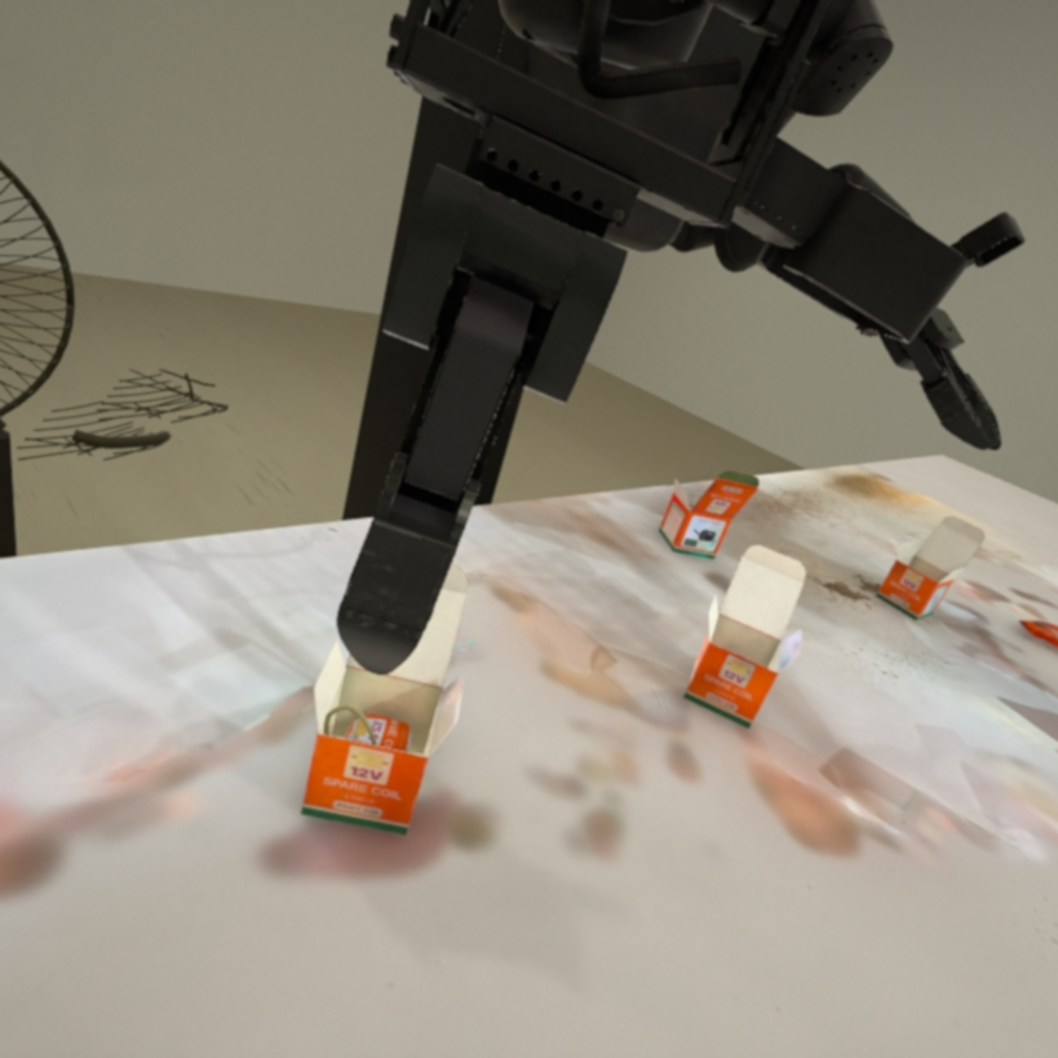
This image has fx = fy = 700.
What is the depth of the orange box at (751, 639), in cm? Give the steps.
True size ≈ 12.6 cm
Edges: (726, 717), (780, 553)
Size in pixels = √((780 − 726)² + (717 − 553)²) = 173 px
Depth = focal length × true size / size in pixels = 700 × 12.6 / 173 = 51.0 cm
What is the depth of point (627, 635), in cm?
53.6
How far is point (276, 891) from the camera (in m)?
0.277
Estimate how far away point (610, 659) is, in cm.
49.9
